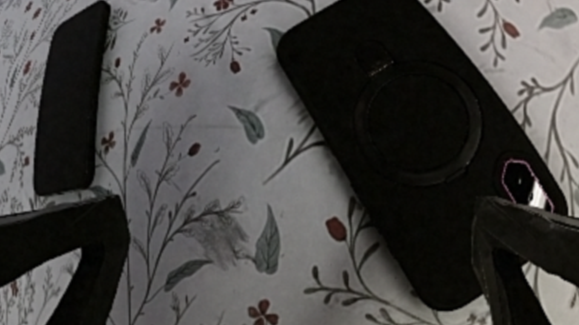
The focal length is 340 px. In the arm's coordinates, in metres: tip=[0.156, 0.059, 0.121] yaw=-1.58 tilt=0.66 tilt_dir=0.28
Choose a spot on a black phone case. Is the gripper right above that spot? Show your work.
Black phone case: at (395, 135)
Going straight down, the gripper lands at: (339, 227)
Offset right in the picture ≈ 0.026 m
Offset up in the picture ≈ 0.037 m
Picture right, in the arm's axes = (cos(yaw), sin(yaw)) = (cos(-1.58), sin(-1.58)) = (-0.009, -1.000)
Picture up, in the arm's axes = (-sin(yaw), cos(yaw)) = (1.000, -0.009)
Move = offset right · picture right + offset up · picture up = 0.026 · (-0.009, -1.000) + 0.037 · (1.000, -0.009) = (0.037, -0.026) m
Goal = tip + move = (0.156, 0.059) + (0.037, -0.026) = (0.193, 0.033) m
Distance to move = √(0.037² + (-0.026)²) = 0.045 m
Lined up (within 0.02 m)? 0.045 ≥ 0.02, so no
